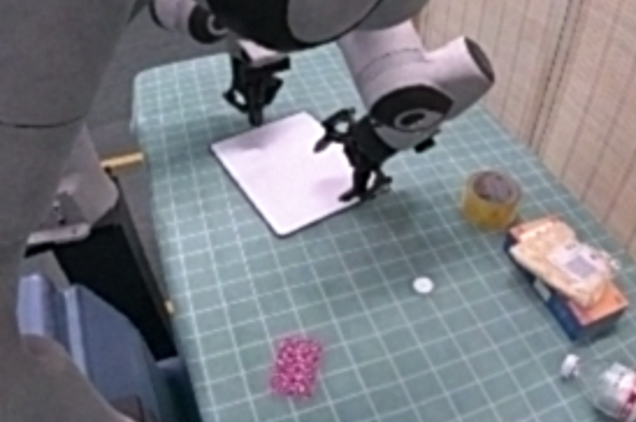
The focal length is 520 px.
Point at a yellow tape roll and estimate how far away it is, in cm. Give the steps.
Pixel: (509, 195)
Edges: (464, 191), (517, 208)
Size in the image = sqrt((517 - 464)**2 + (208 - 191)**2) = 56 px
True size ~ 9.2 cm
Distance from the camera = focal length * true size / size in the image = 520 * 9.2 / 56 = 85.4 cm
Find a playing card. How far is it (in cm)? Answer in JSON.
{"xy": [302, 372], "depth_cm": 65.4}
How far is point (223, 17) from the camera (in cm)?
21.3
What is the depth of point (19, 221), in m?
0.228
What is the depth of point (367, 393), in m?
0.644
